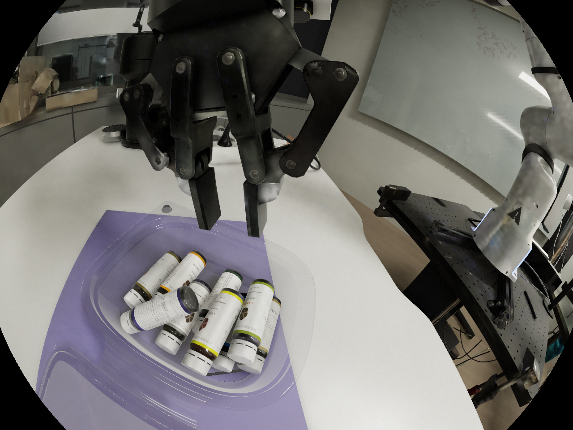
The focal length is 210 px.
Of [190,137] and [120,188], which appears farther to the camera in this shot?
[120,188]

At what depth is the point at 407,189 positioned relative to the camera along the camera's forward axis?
1.654ft

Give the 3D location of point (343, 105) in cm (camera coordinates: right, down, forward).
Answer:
(2.4, -4.6, 7.9)

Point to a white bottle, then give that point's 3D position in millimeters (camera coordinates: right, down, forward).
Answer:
[254,330], at (-25, 89, 146)

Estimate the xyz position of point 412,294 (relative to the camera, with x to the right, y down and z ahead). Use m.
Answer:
(0.316, 0.200, 0.441)

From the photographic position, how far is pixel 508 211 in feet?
0.876

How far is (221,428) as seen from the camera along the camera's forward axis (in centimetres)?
10.1

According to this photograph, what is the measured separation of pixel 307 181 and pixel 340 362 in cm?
41.3

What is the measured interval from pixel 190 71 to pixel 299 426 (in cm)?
25.4

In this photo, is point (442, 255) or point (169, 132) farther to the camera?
point (442, 255)

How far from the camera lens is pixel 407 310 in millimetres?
254

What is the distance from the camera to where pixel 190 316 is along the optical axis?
160mm

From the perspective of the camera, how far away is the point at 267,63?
3.03 inches

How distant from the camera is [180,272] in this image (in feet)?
0.621

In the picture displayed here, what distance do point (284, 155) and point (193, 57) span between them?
0.225ft

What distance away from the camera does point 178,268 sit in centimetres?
19.3

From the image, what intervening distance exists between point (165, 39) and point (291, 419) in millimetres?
277
